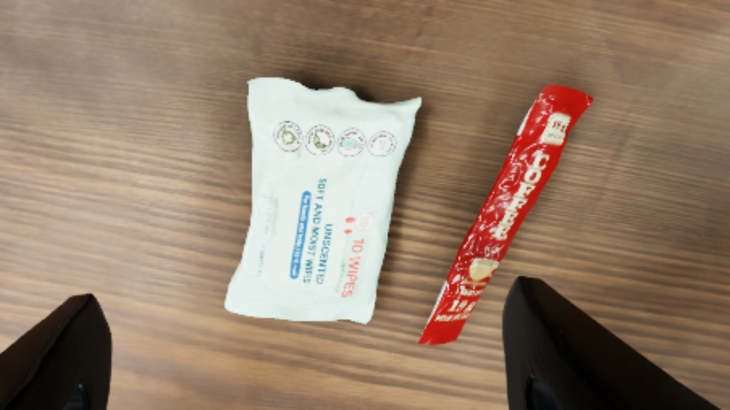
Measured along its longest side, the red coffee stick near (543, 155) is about 6 inches.
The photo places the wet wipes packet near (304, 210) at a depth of 12 inches.
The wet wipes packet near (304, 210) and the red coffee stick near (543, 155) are 5 inches apart.
